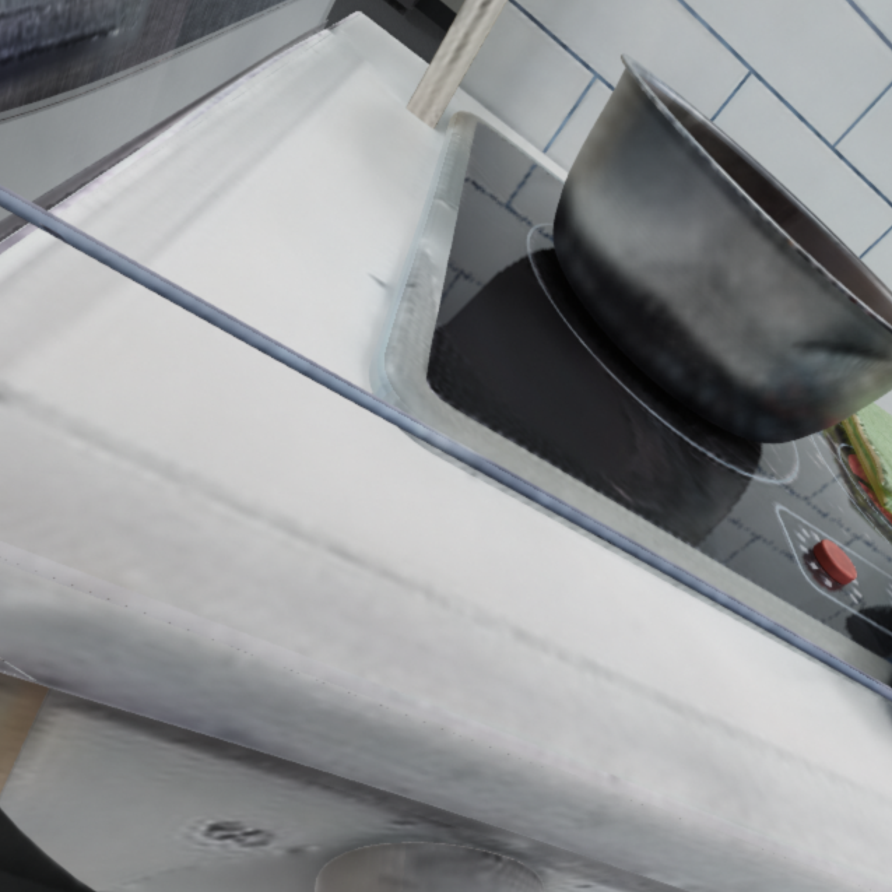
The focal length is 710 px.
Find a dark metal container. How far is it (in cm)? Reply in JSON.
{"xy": [724, 245], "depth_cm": 15.0}
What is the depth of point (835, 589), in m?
0.17
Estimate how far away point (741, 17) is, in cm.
27.3
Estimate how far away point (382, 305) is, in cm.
13.6
